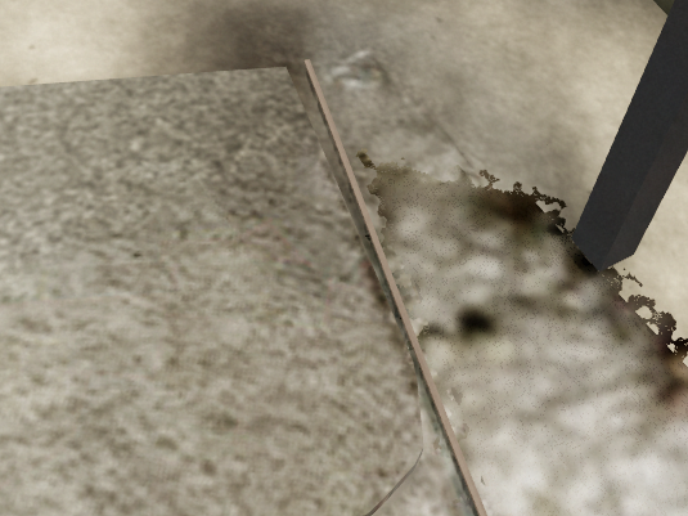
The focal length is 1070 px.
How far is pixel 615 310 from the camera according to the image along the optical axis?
1.005m

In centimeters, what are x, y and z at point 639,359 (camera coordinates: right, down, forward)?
(27.5, 9.5, 97.6)

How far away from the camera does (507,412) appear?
931 mm

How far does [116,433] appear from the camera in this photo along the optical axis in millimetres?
846

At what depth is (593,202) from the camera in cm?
95.9

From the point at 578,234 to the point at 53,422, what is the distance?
48.9 cm

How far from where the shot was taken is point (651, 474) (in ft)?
2.973

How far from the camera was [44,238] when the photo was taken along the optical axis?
938 mm

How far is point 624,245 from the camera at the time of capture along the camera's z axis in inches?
38.38

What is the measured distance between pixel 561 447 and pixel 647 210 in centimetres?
22.4

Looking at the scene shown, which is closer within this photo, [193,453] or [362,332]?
[193,453]

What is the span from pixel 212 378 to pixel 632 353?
38.6 cm

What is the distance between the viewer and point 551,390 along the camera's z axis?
94.9 centimetres

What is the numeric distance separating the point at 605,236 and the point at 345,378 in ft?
0.905

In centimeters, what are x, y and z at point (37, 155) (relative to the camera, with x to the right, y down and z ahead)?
(-27.1, -9.2, 98.9)

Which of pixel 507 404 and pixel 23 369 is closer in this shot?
pixel 23 369

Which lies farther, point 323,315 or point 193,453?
point 323,315

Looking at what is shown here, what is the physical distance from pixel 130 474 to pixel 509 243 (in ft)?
1.371

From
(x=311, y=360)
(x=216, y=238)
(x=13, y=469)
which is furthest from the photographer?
(x=216, y=238)

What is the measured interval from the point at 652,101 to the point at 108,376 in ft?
1.588

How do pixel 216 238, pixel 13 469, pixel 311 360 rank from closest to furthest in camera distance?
1. pixel 13 469
2. pixel 311 360
3. pixel 216 238

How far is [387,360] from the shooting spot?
35.53 inches

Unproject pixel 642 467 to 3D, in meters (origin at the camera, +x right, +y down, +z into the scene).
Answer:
(0.258, 0.182, 0.910)
